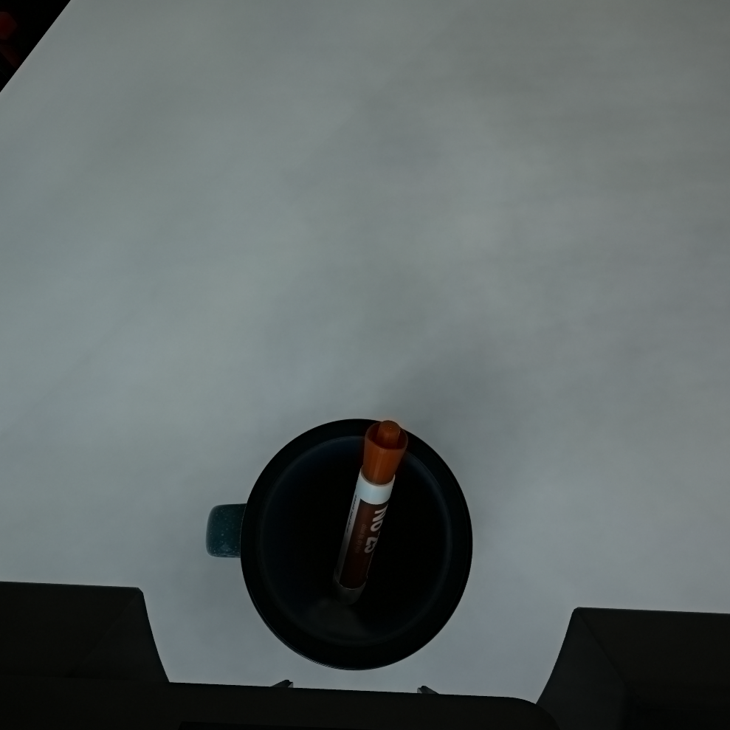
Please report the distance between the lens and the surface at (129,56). 0.481 metres.
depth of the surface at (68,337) 0.369 metres.
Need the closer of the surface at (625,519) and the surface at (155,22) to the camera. The surface at (625,519).
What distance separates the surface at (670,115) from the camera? 0.372 metres.
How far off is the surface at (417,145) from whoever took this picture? 0.394 metres.
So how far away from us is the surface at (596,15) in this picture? 0.421 metres.
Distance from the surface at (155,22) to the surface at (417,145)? 0.344 metres.
